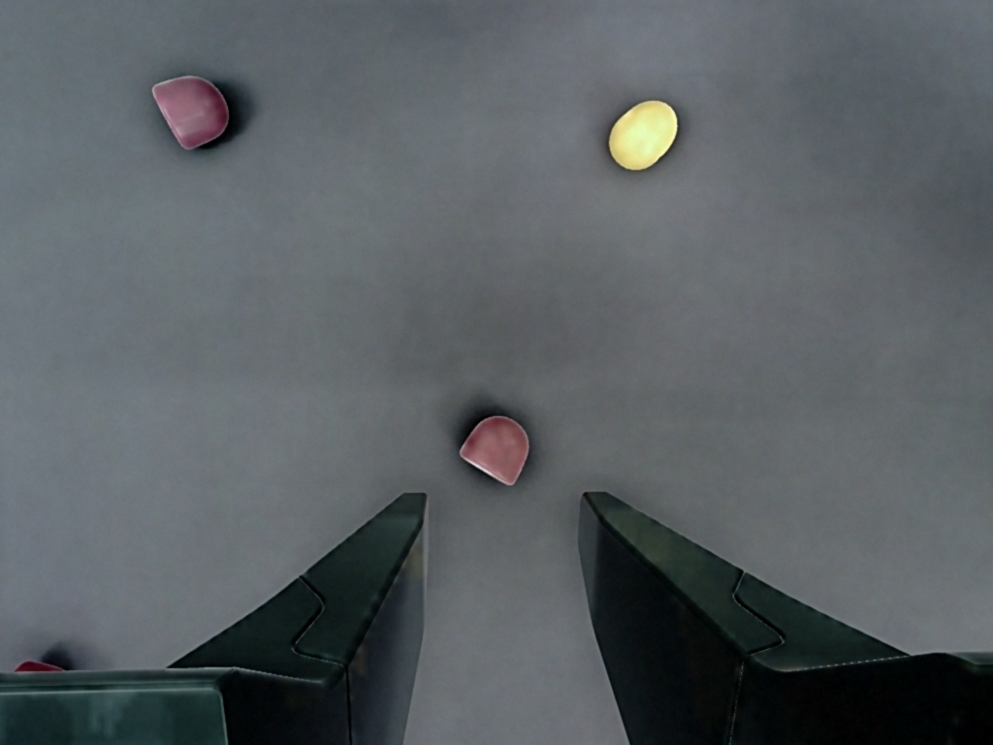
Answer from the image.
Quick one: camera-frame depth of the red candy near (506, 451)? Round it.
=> Looks like 13 cm.
